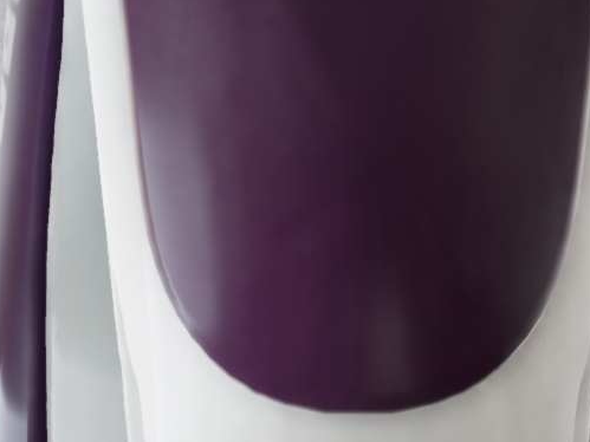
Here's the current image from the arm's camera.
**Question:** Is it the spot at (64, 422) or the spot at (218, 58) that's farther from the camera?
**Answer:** spot at (64, 422)

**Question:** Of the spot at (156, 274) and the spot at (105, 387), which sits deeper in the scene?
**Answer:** spot at (105, 387)

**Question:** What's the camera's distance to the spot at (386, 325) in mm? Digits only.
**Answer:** 57

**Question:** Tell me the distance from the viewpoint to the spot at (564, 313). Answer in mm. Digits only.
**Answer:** 65

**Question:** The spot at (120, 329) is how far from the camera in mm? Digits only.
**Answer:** 72

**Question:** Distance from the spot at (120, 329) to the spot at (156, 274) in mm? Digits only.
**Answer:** 9

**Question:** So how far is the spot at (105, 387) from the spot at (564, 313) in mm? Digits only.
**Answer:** 75

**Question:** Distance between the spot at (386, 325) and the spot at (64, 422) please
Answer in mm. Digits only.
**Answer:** 85

